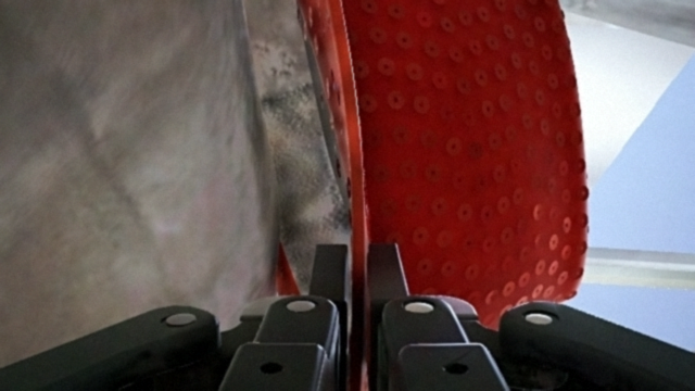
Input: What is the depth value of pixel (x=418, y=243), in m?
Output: It's 0.189 meters away.
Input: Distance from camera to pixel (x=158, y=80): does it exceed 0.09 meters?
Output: yes
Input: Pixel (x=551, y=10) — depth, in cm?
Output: The camera is 22.5 centimeters from pixel (x=551, y=10).
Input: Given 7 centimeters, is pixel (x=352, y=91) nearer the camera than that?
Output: no
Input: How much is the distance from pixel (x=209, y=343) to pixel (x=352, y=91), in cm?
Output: I'd say 5.9 centimeters.
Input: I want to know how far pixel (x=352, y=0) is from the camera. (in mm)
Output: That's 191 millimeters.
